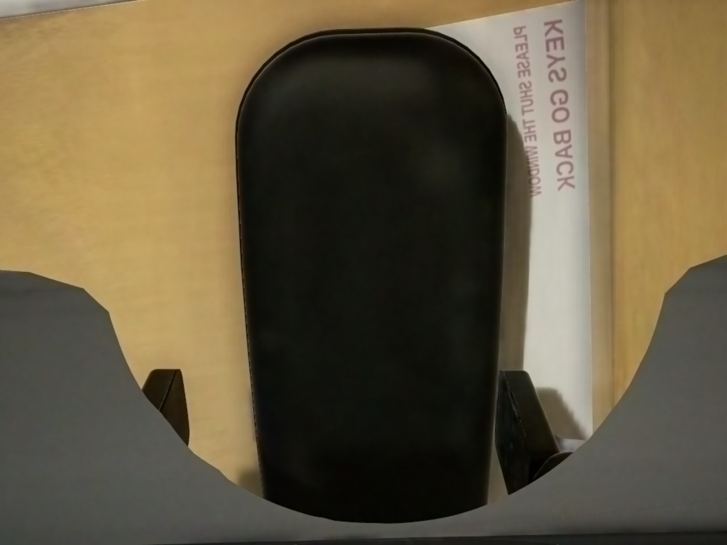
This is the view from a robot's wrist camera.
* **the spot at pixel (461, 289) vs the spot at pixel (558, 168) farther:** spot at pixel (558, 168)
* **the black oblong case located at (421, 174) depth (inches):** 6.8
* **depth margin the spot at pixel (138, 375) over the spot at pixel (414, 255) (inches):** 1.9
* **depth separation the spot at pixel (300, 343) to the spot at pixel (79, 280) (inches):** 1.2
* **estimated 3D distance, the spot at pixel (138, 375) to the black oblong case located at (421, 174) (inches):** 4.4
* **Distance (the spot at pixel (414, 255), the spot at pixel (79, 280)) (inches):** 4.0
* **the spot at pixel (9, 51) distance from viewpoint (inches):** 7.6
